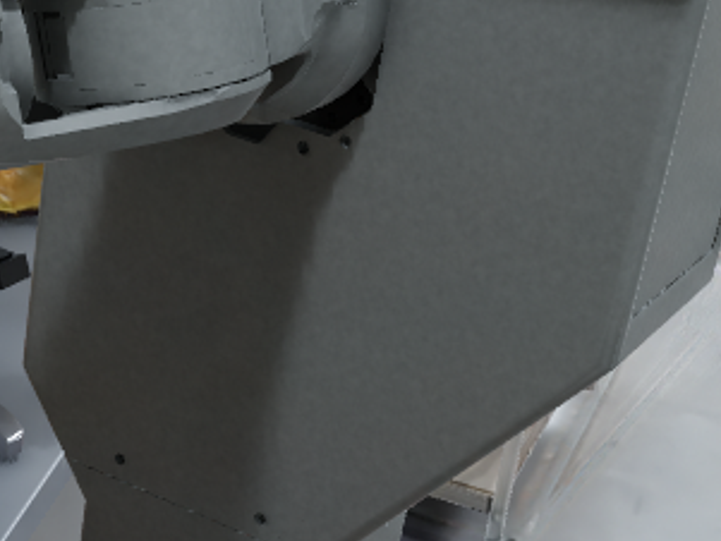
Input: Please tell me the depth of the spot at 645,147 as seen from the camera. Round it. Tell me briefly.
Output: The camera is 103 centimeters from the spot at 645,147.
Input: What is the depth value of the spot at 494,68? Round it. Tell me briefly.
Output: Roughly 106 centimeters.
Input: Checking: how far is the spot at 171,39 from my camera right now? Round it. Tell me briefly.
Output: Depth: 95 centimeters.
